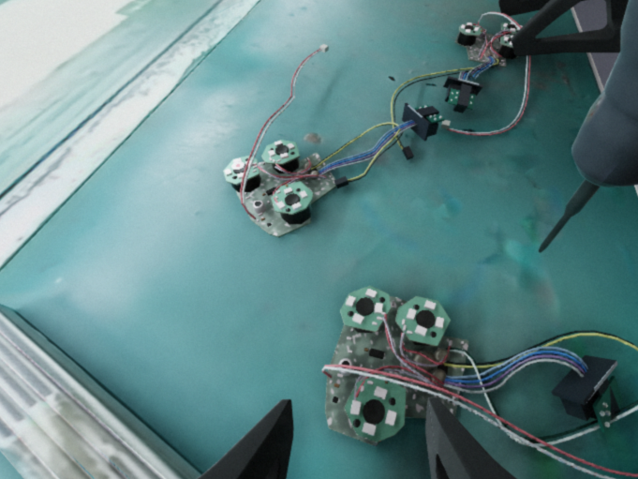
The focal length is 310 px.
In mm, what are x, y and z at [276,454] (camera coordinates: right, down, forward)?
(-8, 56, 84)

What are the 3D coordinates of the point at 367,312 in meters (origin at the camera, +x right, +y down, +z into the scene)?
(0.023, 0.029, 0.123)

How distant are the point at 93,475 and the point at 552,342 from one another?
0.541 ft

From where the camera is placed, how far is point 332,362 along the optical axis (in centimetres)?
12.6

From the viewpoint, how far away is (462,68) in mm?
227

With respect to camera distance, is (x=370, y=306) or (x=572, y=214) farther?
(x=370, y=306)

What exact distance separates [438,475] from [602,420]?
0.062 metres

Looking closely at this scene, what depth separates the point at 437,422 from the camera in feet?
0.254

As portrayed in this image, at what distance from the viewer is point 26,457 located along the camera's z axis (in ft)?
0.392

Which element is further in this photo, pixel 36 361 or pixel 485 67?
pixel 485 67

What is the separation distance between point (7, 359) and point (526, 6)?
0.396m

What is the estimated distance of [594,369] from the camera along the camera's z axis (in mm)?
90

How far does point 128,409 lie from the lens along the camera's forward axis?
131 millimetres

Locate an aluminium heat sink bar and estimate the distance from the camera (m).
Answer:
(25, 381), 0.135 m

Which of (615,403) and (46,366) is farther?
(46,366)

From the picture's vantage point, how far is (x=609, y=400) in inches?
3.39

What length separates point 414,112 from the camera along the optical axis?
6.81 inches

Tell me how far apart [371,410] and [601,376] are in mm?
80
